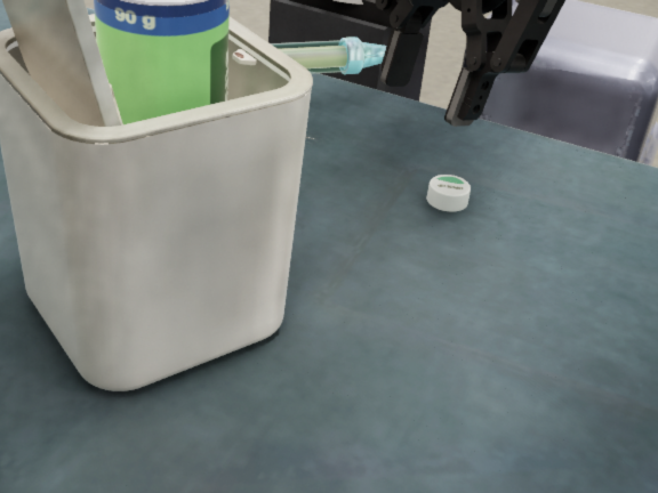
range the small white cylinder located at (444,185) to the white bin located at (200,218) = 26.9cm
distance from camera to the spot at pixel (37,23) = 41.5cm
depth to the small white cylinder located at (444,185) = 66.7cm
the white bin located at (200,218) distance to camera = 44.5cm
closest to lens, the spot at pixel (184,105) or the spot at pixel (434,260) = The spot at pixel (184,105)
